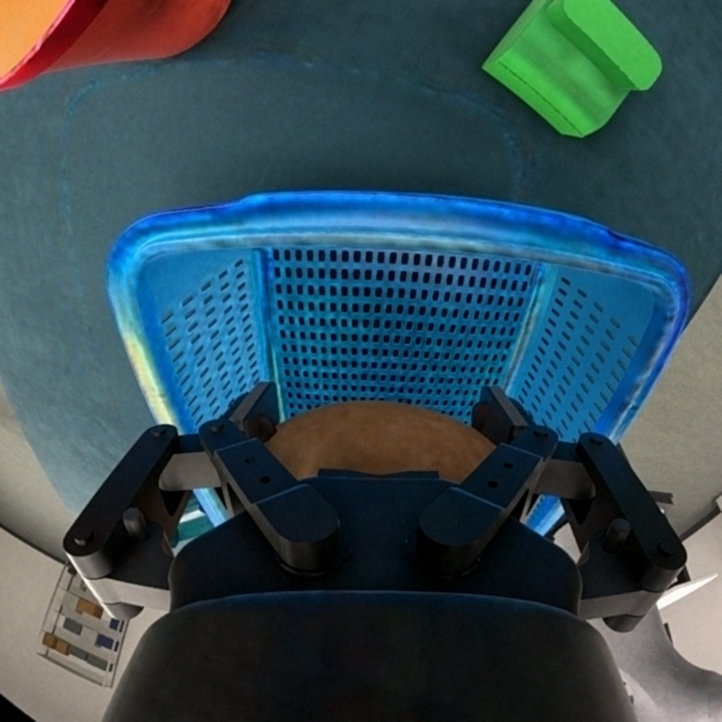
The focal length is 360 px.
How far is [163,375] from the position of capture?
156 millimetres

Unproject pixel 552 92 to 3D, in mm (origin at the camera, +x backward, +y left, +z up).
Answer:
(-126, -94, 132)

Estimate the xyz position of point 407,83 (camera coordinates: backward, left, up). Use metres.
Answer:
(-0.156, -0.025, 0.150)

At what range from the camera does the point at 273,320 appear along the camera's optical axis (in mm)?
247

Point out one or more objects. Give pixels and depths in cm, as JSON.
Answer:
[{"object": "green block", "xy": [580, 55], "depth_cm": 10.7}, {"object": "blue basket", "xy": [180, 263], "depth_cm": 14.8}]

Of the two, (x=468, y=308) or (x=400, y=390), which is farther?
(x=400, y=390)

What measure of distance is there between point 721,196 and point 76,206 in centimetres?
49.4

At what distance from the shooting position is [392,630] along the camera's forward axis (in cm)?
2.4

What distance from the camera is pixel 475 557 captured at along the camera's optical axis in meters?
0.058

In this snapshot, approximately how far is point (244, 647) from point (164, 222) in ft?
0.433

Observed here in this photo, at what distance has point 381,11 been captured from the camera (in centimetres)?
12.9

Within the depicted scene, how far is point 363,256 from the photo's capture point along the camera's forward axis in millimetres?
217

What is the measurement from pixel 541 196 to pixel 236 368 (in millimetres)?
223

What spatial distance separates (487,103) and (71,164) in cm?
27.8

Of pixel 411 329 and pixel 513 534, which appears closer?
pixel 513 534

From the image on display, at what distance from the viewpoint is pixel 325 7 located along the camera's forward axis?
0.128 m

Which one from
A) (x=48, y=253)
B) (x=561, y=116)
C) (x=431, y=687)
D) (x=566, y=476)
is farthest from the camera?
(x=48, y=253)

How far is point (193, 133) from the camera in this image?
172mm
